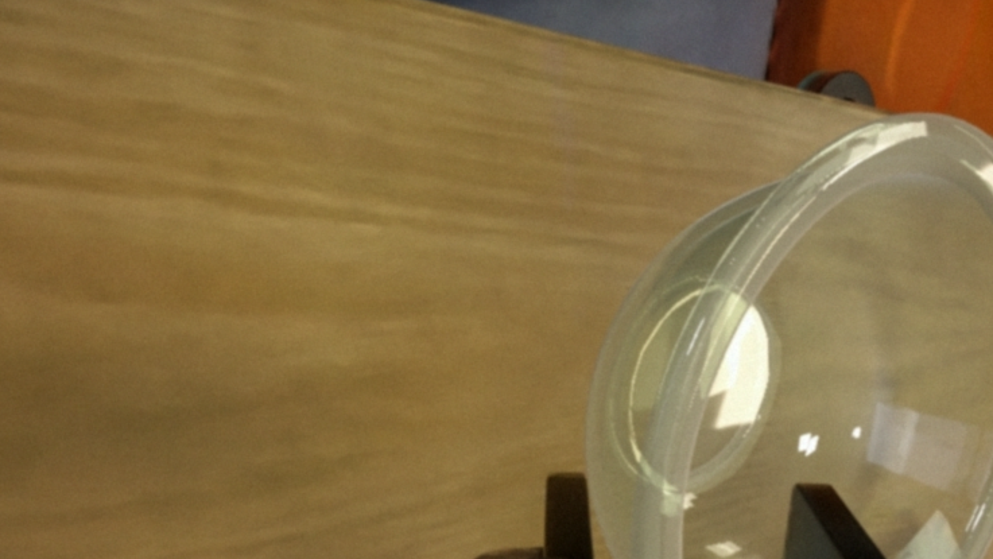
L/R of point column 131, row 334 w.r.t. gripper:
left
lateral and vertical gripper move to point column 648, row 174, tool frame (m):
right: 0.01; up: 0.06
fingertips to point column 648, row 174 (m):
0.13
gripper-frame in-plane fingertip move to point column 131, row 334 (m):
left: 0.11; up: 0.03
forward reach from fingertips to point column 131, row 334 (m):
0.04
